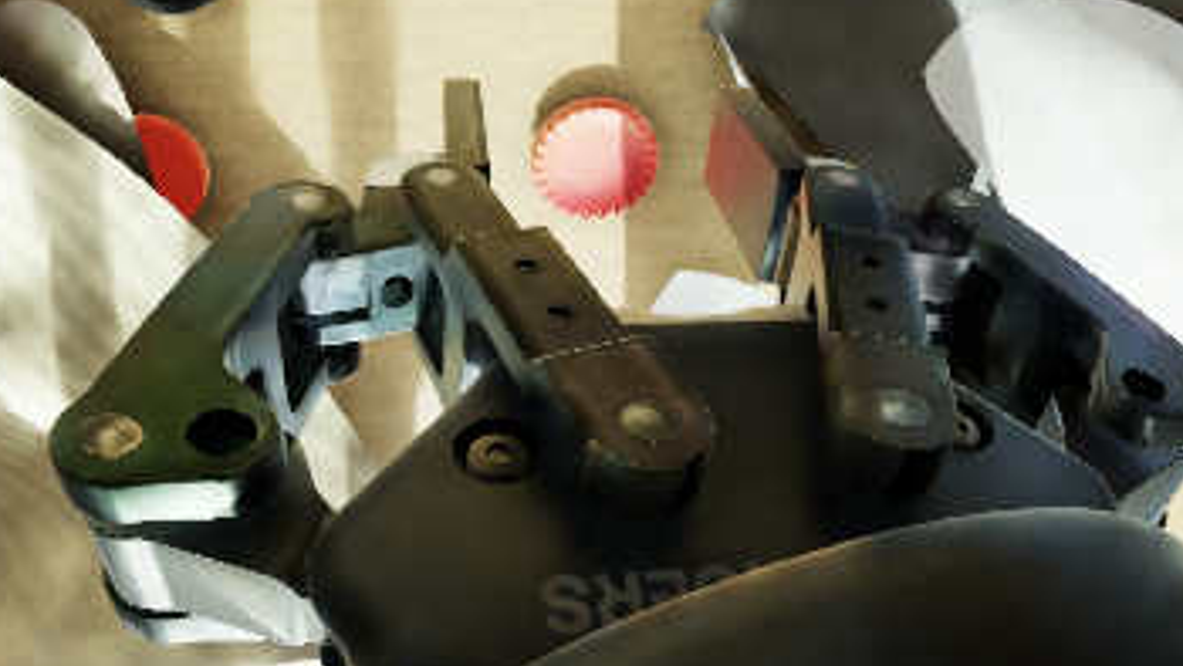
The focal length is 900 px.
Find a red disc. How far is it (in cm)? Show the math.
Pixel: (613, 167)
Edge pixels: (531, 158), (659, 158)
Apparent size = 659 − 531 = 128 px
Actual size ≈ 3.2 cm
Distance = focal length × actual size / apparent size = 900 × 3.2 / 128 = 22.5 cm
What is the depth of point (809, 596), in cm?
4.1
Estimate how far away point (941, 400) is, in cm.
7.7
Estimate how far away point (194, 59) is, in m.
0.208
